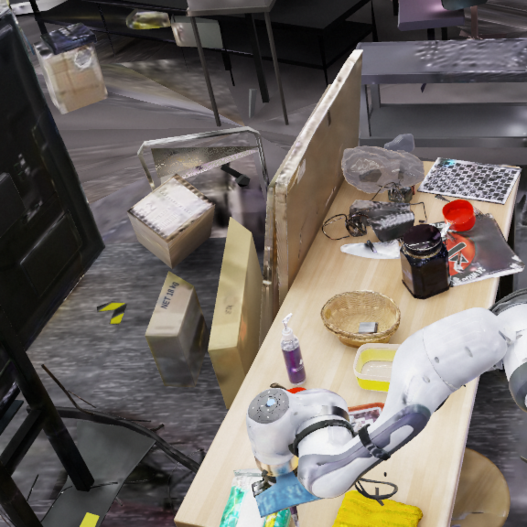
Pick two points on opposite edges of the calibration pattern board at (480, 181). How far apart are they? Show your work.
Actual size ≈ 30.1 cm
Edge pixels: (427, 173), (513, 187)
Size in pixels = √((513 - 427)² + (187 - 173)²) = 87 px
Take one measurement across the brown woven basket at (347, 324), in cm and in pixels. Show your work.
Actual size ≈ 22.1 cm
Edge pixels: (320, 314), (400, 314)
Size in pixels = 400 - 320 = 80 px
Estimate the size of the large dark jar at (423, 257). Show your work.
Actual size ≈ 21.2 cm
Edge pixels: (420, 224), (428, 298)
Size in pixels = √((428 - 420)² + (298 - 224)²) = 74 px
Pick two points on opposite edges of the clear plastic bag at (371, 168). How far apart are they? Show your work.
Actual size ≈ 26.5 cm
Edge pixels: (344, 176), (417, 157)
Size in pixels = √((417 - 344)² + (176 - 157)²) = 75 px
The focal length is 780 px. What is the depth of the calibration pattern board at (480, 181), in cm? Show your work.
Depth = focal length · actual size / size in pixels = 780 · 30.1 / 87 = 269.9 cm
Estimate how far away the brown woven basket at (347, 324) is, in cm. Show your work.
Depth = focal length · actual size / size in pixels = 780 · 22.1 / 80 = 215.5 cm
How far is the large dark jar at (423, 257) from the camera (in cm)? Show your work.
Depth = focal length · actual size / size in pixels = 780 · 21.2 / 74 = 223.5 cm
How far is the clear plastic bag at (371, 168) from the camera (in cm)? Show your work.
Depth = focal length · actual size / size in pixels = 780 · 26.5 / 75 = 275.6 cm
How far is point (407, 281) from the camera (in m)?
2.246
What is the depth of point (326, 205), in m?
2.605
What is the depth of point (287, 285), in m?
2.336
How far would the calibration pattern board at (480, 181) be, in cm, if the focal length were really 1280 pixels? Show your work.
Depth = focal length · actual size / size in pixels = 1280 · 30.1 / 87 = 442.9 cm
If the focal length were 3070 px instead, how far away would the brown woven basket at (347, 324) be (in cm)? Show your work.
Depth = focal length · actual size / size in pixels = 3070 · 22.1 / 80 = 848.1 cm
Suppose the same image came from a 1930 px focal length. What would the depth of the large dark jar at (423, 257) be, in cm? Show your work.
Depth = focal length · actual size / size in pixels = 1930 · 21.2 / 74 = 552.9 cm
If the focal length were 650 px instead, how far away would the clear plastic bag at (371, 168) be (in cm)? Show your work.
Depth = focal length · actual size / size in pixels = 650 · 26.5 / 75 = 229.7 cm
